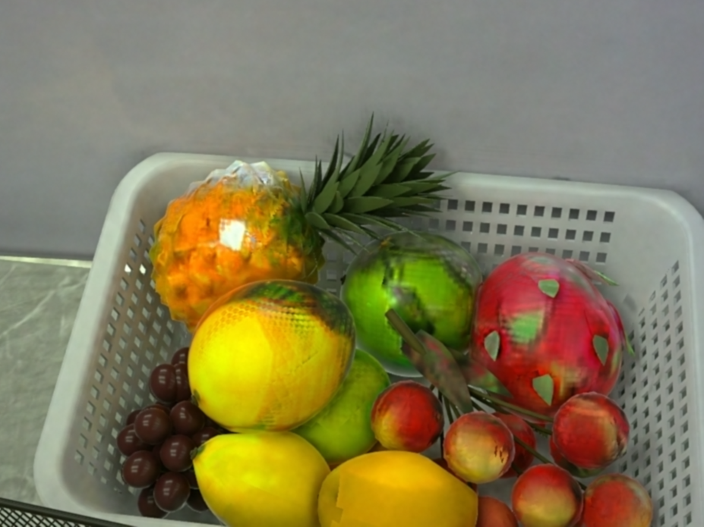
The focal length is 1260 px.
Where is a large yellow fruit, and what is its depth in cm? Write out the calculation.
Location: (289, 330)
Edge pixels: (188, 356), (354, 356)
Apparent size = 354 − 188 = 166 px
Actual size ≈ 9.0 cm
Distance = focal length × actual size / apparent size = 1260 × 9.0 / 166 = 68.3 cm
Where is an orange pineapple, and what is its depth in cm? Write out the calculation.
Location: (203, 239)
Edge pixels: (152, 271), (430, 161)
Apparent size = √((430 − 152)² + (271 − 161)²) = 299 px
Actual size ≈ 17.3 cm
Distance = focal length × actual size / apparent size = 1260 × 17.3 / 299 = 72.9 cm
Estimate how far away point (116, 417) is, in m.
0.79
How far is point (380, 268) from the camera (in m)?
0.76
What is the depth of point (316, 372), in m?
0.66
